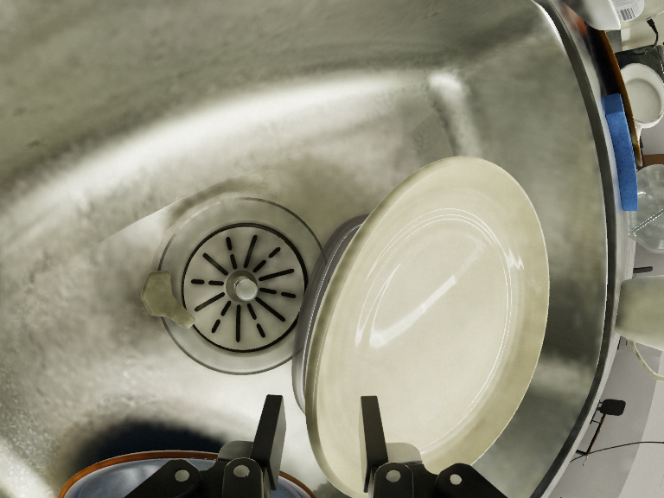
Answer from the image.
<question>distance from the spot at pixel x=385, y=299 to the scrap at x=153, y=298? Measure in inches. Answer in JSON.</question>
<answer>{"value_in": 5.2}</answer>
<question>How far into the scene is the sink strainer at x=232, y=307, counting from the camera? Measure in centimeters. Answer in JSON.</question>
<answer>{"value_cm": 19.2}</answer>
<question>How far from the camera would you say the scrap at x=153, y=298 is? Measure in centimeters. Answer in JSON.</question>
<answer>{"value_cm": 14.8}</answer>
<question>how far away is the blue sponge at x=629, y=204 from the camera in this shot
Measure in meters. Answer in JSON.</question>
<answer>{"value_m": 0.198}</answer>
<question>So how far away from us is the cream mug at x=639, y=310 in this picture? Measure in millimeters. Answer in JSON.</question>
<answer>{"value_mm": 187}</answer>
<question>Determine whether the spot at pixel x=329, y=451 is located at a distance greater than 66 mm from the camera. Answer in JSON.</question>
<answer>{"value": true}</answer>
